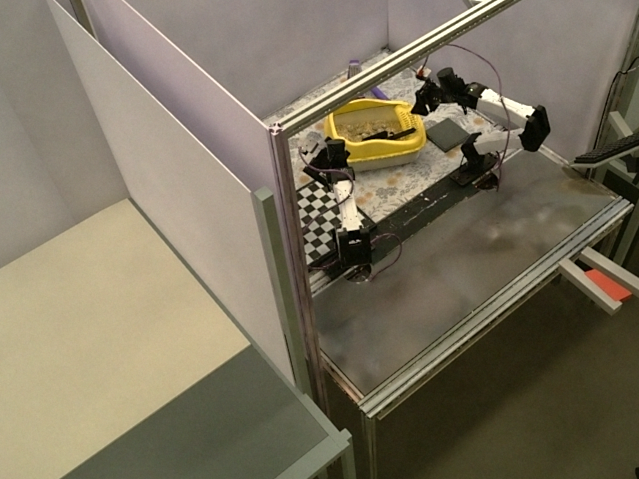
Input: between the point at [469, 93] and the grey square plate @ [441, 139] which is further from camera
Output: the grey square plate @ [441, 139]
Input: Camera-to-point at [380, 138] range? No need to be exact. Write numbers in words.
Output: two hundred seventy-one centimetres
Input: Say the depth of the point at [370, 268]. No need to be exact. Write numbers in words.
Output: two hundred forty-seven centimetres
Input: How far away from the viewer does the point at [281, 112] sit? No need to be exact. Write numbers in words.
Output: two hundred eighty-nine centimetres
Input: Who is nearer to the camera, the point at [325, 98] or the point at [520, 129]?
Output: the point at [325, 98]
Input: Tell me the distance from the camera to the point at [371, 427]. No need to be exact. Write numbers in words.
Output: two hundred nineteen centimetres
Input: what is distance between the point at [469, 93] and the point at [370, 268]
No need to be exact. Write numbers in words.
Output: sixty-eight centimetres
